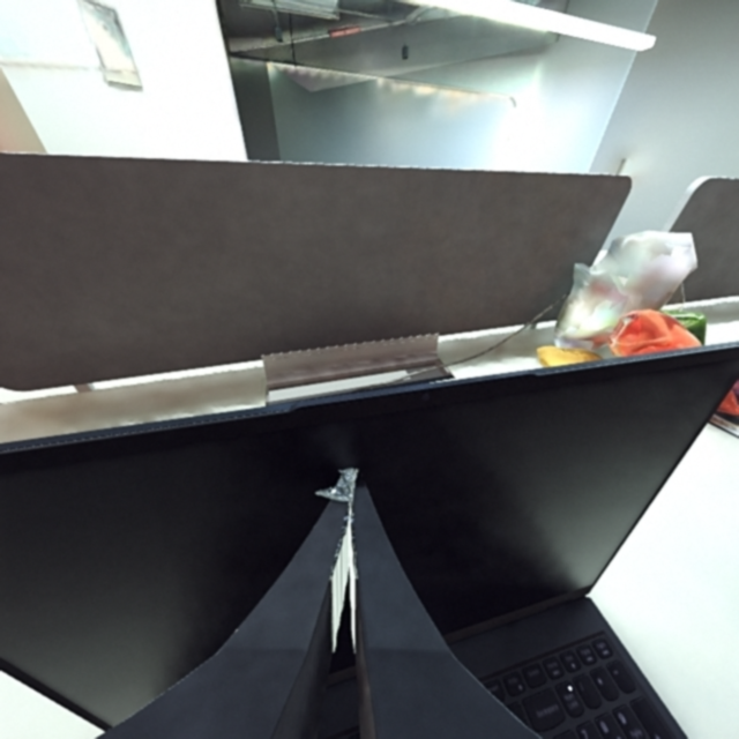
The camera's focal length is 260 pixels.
Is it the case that the point at (185, 547) lies farther from the camera than the whitish plastic bag located at (601, 295)? (yes/no)
No.
Is it the case that the point at (116, 433) lies farther from the camera than the point at (564, 574)? (yes/no)
No.
Is it the case that the point at (159, 229) lies farther from the camera than the point at (8, 402)? (yes/no)
No.
Is it the case that the point at (7, 185) lies farther from the camera than the point at (437, 254)? (yes/no)
No.
How far from the point at (185, 547) is the whitish plastic bag located at (601, 295)? In centimeters, please.
Best guess: 76.1 centimeters.
